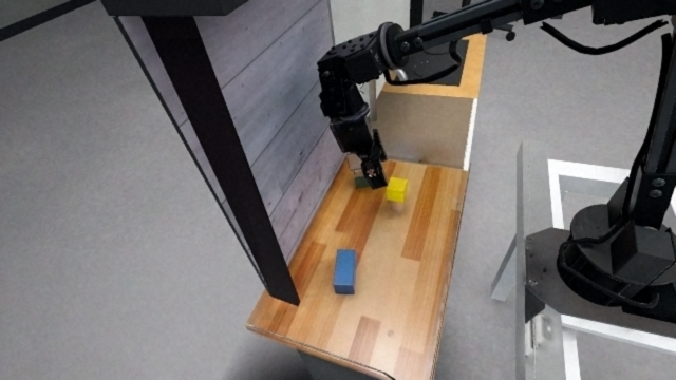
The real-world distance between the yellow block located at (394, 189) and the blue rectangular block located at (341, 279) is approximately 169 mm.
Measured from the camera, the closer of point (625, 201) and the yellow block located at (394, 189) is point (625, 201).
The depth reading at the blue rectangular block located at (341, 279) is 471 mm.
